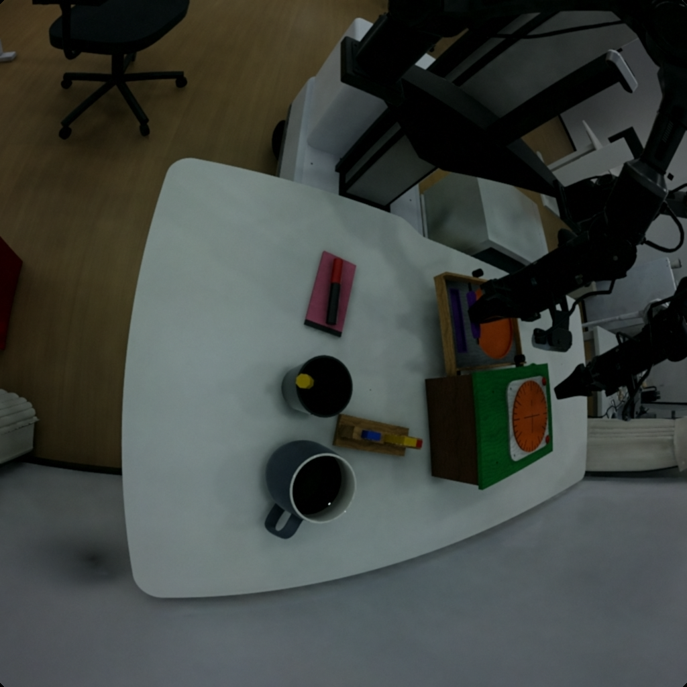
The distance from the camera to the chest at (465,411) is 453 millimetres.
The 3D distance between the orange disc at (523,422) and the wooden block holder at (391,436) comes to 233 millimetres.
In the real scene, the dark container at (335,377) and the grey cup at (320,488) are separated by 137 millimetres, point to point.
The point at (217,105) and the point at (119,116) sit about 465 millimetres from each other.
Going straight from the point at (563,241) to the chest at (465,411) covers 1867 millimetres.
